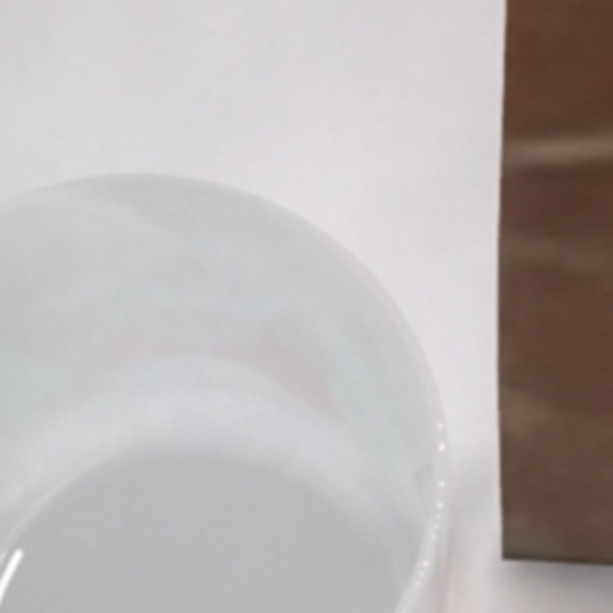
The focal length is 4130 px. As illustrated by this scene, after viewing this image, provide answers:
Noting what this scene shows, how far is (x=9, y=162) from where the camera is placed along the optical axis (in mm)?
531

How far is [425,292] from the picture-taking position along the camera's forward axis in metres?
0.521

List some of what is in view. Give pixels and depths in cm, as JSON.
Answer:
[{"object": "clear plastic cup", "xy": [134, 383], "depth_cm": 50.2}]

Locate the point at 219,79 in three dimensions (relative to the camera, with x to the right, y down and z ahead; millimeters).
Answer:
(-11, -29, 533)

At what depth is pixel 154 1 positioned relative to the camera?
1.762 ft

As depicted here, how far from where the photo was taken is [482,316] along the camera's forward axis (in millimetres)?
519

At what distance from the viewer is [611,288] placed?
16.52 inches

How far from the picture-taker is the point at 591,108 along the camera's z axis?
1.244 ft

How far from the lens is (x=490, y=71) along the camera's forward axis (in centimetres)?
53.1

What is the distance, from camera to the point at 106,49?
53.5 centimetres
